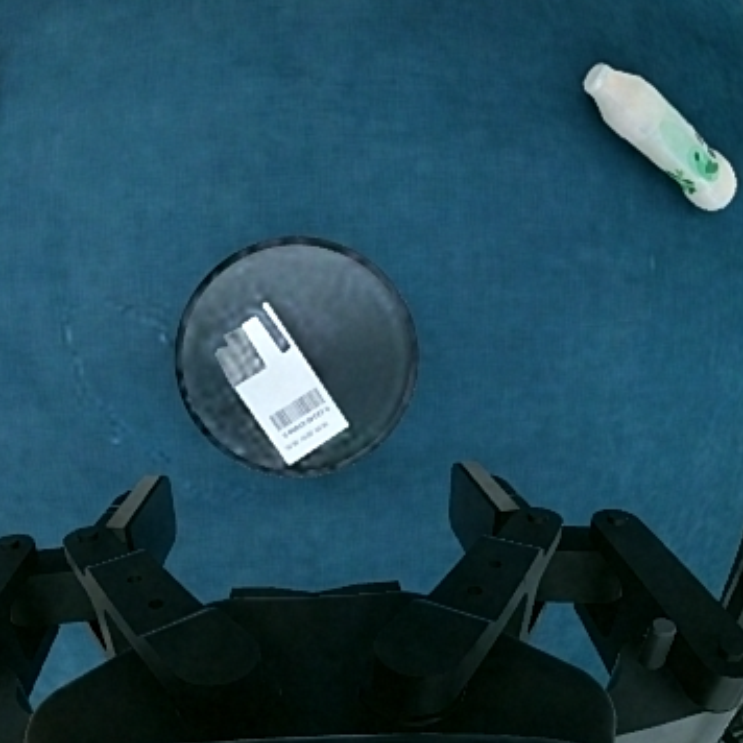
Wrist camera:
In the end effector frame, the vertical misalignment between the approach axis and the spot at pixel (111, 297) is 5.8 centimetres up.
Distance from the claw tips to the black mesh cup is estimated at 3.8 centimetres.
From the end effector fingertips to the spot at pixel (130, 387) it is 15.3 centimetres.
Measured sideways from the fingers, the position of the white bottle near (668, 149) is 20.9 centimetres to the right.
